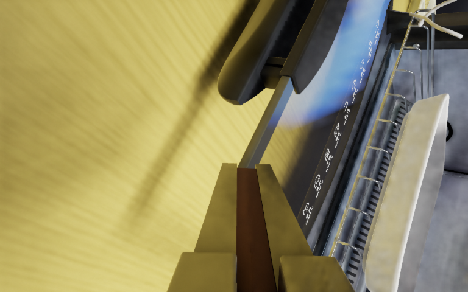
**Report the depth value at the white square dish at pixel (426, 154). Answer in cm.**
19.1 cm

**Need to align with the spot at pixel (325, 197): what's my horizontal and vertical correction (cm)?**
6.0 cm right, 6.0 cm down

**How far are the tips of the gripper jaws from the spot at pixel (354, 204) (cm)?**
25.6 cm

**Please estimate how far the spot at pixel (144, 67) lies ahead of the gripper tips along its pointing axis. Answer in cm.**
6.0 cm

**How far does the spot at pixel (325, 197) lie from the point of view of this shot (cm)?**
22.6 cm

**Calculate the gripper-frame translation, excluding approach, that aligns the gripper with the spot at pixel (144, 67). Answer in cm.**
4.1 cm left, 3.1 cm up

**To center the gripper on the white square dish, go left or right?**
right

